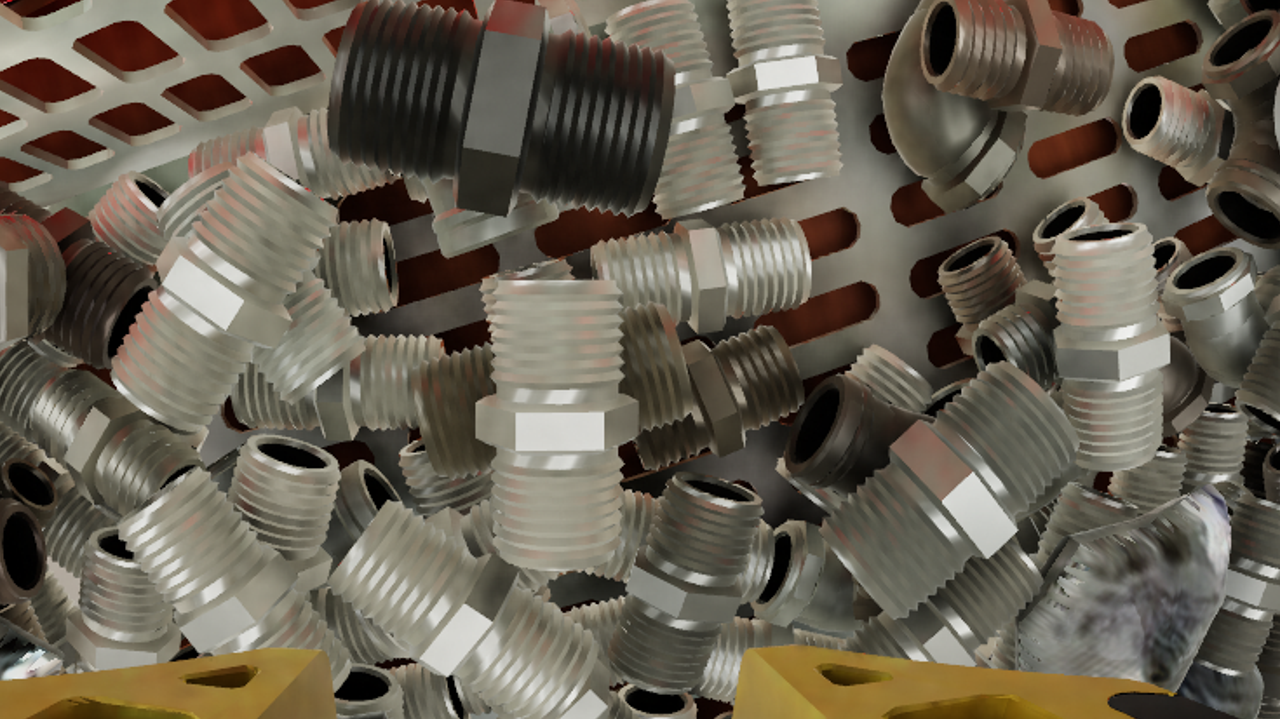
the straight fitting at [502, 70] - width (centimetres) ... 3.1
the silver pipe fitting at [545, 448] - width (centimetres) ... 2.4
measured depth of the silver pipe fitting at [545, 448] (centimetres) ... 12.3
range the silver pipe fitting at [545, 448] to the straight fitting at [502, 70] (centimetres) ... 5.2
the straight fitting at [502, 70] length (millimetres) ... 46
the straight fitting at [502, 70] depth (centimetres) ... 11.8
